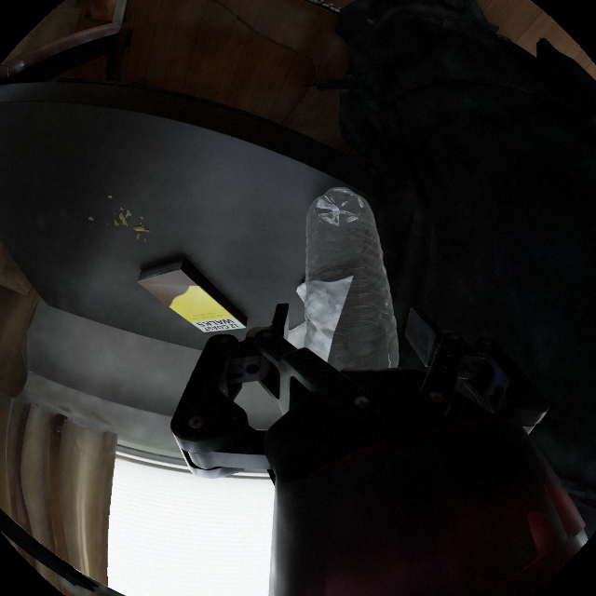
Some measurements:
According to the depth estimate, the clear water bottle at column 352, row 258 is 16 centimetres from the camera.
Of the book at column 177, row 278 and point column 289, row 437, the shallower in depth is point column 289, row 437.
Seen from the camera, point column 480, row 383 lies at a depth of 11 centimetres.
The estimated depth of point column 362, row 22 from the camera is 24 centimetres.
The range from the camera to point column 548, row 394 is 11 centimetres.
